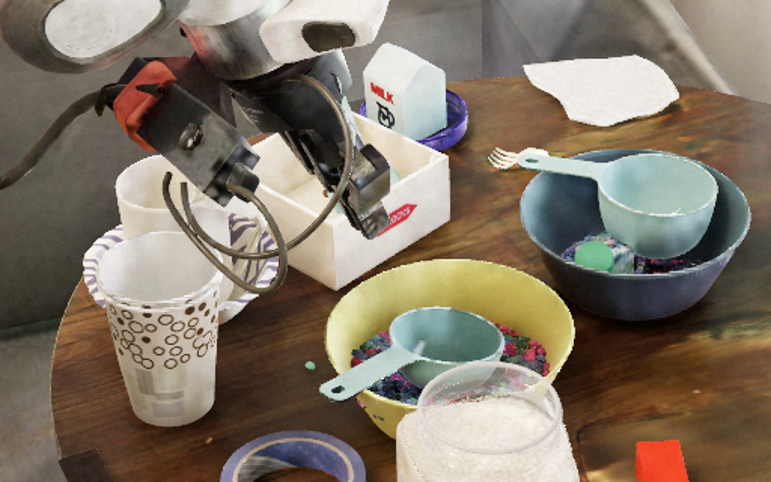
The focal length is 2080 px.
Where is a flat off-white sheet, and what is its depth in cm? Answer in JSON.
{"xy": [639, 95], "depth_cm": 183.9}
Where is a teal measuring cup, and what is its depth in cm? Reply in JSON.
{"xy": [432, 333], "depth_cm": 151.1}
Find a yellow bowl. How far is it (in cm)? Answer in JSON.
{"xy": [527, 294], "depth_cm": 151.6}
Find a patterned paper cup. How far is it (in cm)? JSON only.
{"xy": [158, 359], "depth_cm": 145.2}
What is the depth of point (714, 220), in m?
1.624
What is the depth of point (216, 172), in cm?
123.0
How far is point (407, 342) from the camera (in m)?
1.501
